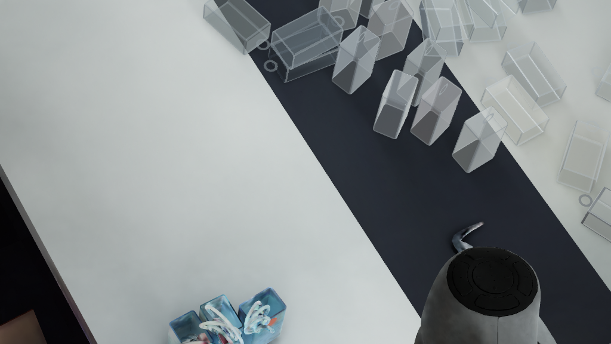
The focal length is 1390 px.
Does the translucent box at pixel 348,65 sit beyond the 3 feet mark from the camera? yes
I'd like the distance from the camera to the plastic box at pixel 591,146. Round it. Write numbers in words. five feet
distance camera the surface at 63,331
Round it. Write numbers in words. seven feet
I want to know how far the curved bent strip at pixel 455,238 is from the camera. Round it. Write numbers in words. five feet
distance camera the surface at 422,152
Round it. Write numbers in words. five feet
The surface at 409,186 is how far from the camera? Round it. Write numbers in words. five feet
